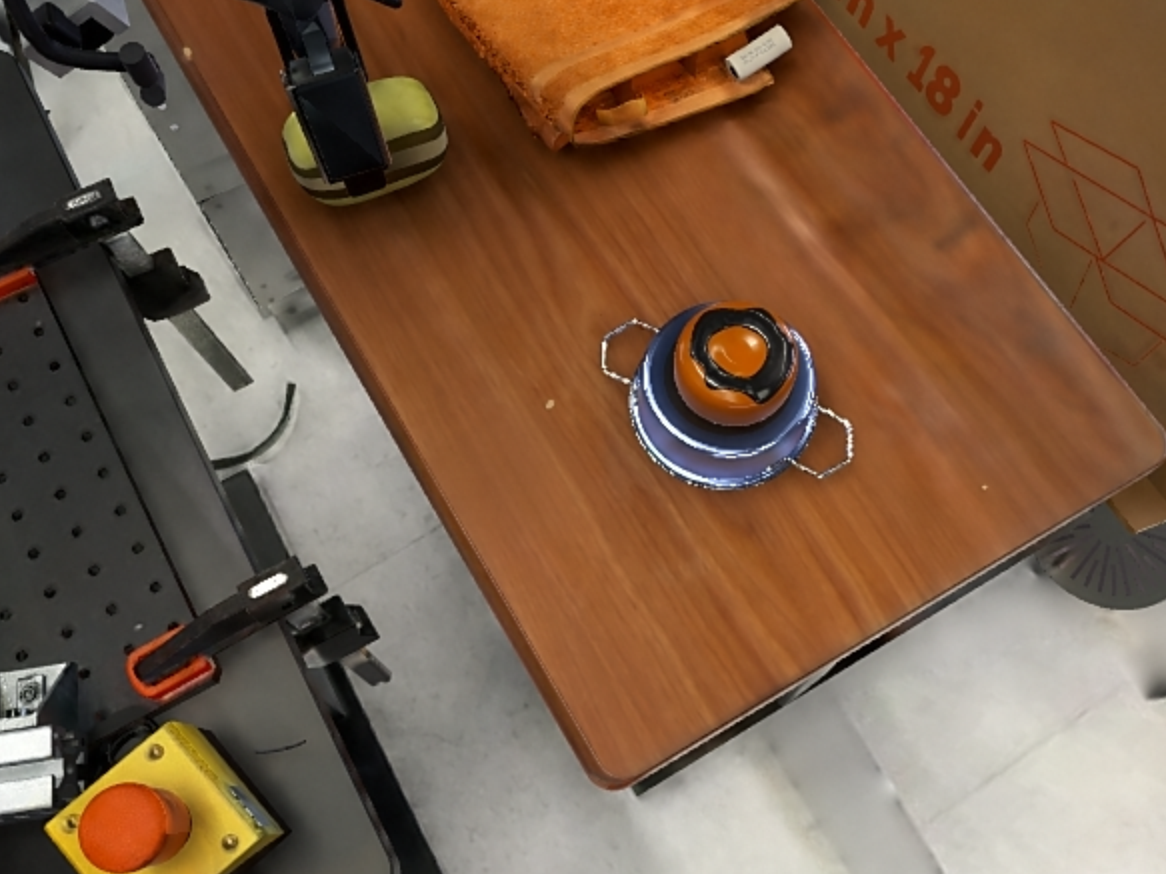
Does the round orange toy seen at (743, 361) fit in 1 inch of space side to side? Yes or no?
no
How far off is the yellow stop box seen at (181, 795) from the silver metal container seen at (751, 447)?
12.5 inches
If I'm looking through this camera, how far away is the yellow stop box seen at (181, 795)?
19.9 inches
